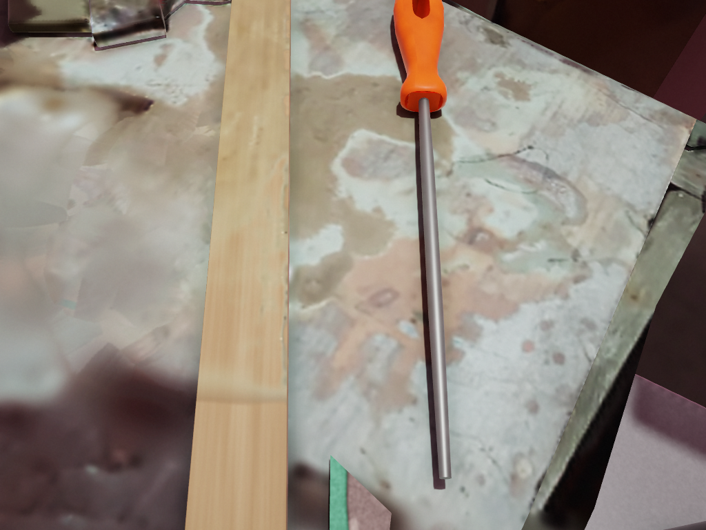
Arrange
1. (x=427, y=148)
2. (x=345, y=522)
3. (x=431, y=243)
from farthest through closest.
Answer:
(x=427, y=148)
(x=431, y=243)
(x=345, y=522)

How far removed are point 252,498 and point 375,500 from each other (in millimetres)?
47

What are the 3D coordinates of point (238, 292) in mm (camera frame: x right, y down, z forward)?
(-52, 12, 251)

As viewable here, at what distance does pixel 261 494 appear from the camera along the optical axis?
8.24 inches

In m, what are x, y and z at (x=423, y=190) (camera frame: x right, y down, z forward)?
(0.036, -0.038, 0.286)

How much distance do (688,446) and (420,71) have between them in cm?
65.1

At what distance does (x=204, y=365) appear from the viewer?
23.4 cm

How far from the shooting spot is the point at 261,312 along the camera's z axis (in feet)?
0.807

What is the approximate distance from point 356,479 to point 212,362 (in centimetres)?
7.6

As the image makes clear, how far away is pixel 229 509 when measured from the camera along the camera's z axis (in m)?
0.207

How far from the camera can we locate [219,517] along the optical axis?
20.5cm

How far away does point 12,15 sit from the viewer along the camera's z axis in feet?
1.156

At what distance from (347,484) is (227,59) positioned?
0.242 m

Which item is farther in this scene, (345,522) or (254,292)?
(254,292)

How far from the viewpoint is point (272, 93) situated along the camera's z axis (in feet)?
1.024

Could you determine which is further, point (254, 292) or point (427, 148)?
point (427, 148)

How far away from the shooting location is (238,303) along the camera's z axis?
0.248 metres
